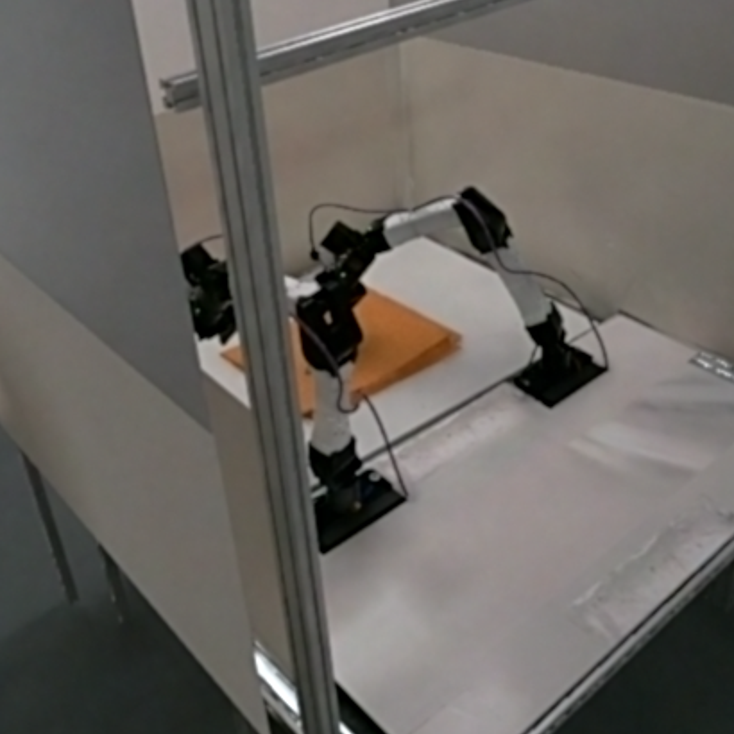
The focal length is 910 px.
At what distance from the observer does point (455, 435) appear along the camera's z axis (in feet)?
6.33

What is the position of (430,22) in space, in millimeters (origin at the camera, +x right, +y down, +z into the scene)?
(72, -396, 1016)

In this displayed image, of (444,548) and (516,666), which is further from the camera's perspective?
(444,548)

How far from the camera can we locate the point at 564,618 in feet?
5.10

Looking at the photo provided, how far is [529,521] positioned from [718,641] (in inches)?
38.62

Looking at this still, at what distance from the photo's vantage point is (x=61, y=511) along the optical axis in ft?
9.58

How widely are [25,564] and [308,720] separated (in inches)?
66.87

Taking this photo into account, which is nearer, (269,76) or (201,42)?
(201,42)

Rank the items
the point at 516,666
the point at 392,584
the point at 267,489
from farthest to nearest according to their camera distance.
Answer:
the point at 392,584, the point at 516,666, the point at 267,489

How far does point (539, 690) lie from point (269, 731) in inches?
16.48

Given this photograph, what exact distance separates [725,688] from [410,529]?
1071 mm

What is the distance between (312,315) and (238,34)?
0.75 metres

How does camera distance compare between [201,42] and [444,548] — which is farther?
[444,548]

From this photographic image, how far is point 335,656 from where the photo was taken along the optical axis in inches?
59.66

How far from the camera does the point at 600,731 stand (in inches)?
87.73

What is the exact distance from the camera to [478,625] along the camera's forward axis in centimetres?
155.1

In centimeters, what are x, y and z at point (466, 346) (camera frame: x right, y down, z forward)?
(23.4, -5.7, 219.3)

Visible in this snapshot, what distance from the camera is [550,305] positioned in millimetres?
1999

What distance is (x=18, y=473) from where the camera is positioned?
10.099 feet

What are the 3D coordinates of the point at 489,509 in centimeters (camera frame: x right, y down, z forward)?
(22.8, 26.0, 175.9)

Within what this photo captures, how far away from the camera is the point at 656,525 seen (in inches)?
67.26

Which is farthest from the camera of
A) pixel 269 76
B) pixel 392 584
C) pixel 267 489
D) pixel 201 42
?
pixel 392 584

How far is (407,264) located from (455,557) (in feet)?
3.52
